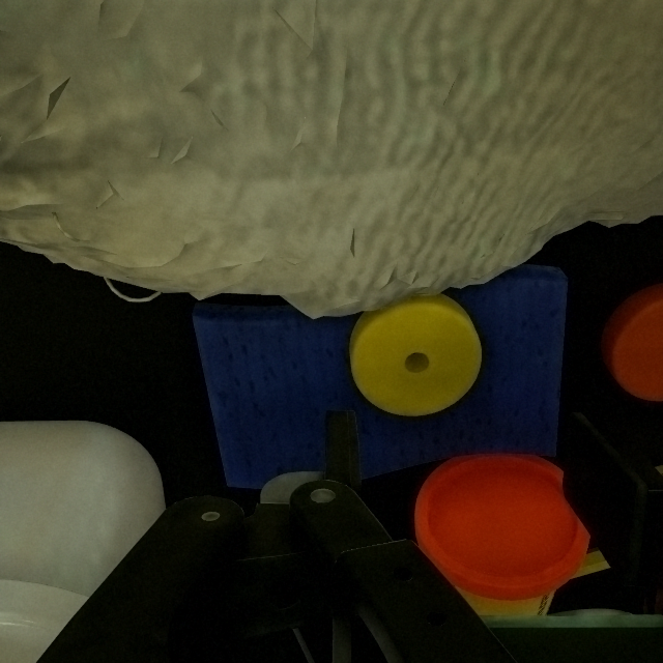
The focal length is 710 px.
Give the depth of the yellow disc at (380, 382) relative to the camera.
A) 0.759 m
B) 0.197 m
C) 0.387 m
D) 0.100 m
B
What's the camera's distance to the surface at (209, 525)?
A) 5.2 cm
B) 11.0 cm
B
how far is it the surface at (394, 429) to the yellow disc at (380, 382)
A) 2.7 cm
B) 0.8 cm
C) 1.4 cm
A
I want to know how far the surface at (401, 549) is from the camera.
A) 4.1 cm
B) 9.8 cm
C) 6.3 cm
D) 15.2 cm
B
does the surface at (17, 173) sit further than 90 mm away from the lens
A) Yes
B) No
A
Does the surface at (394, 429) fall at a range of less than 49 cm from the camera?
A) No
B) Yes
B
